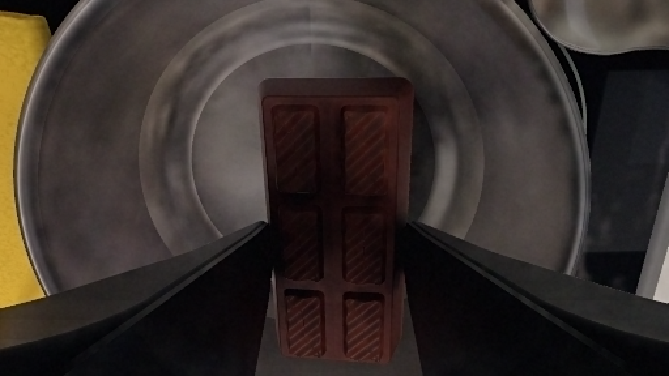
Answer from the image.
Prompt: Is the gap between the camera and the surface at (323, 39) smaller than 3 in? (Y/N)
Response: N.

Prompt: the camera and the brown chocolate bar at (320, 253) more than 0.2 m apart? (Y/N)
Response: N.

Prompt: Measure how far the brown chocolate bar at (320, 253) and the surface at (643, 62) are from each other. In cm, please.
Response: 10.8 cm.

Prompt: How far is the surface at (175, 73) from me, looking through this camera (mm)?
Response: 117 mm.

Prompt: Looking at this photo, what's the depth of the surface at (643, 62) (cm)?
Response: 12.4 cm.

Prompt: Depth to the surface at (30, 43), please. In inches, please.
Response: 4.5 in.

